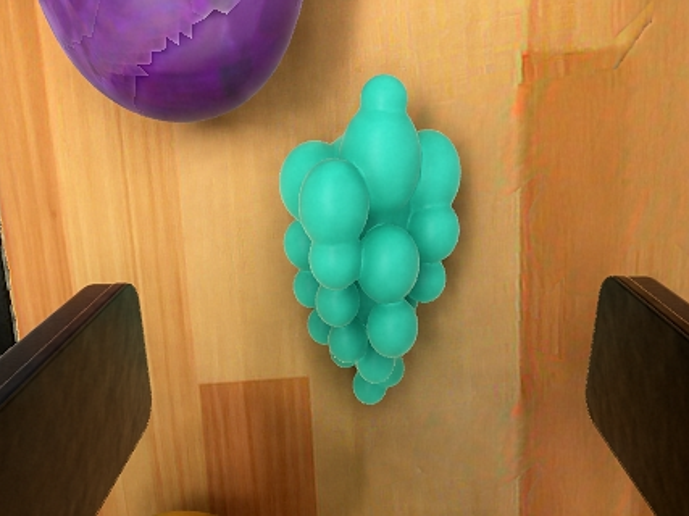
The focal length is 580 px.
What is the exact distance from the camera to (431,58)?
14.9 centimetres

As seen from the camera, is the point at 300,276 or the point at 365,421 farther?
the point at 365,421

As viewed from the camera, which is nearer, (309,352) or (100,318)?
(100,318)

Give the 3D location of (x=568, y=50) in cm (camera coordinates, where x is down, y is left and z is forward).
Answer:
(-5.4, -5.9, 15.0)

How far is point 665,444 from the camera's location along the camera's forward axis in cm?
6.2

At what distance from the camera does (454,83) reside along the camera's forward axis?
150mm

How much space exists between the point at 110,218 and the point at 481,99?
102 millimetres

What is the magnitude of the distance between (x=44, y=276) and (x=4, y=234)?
1.4 cm

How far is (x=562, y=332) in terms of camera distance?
0.16 m

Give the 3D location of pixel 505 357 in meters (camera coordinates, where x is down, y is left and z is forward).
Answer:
(0.028, -0.046, 0.164)

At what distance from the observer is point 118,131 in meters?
0.15

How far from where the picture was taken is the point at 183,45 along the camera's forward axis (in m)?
0.10

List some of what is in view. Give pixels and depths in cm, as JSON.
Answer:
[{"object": "teal bumpy toy", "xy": [360, 215], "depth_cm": 11.6}]

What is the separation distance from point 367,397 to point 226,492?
0.172ft

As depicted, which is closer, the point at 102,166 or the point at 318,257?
the point at 318,257

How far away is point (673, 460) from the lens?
6.1 centimetres

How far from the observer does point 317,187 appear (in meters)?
0.11

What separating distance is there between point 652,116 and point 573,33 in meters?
0.03
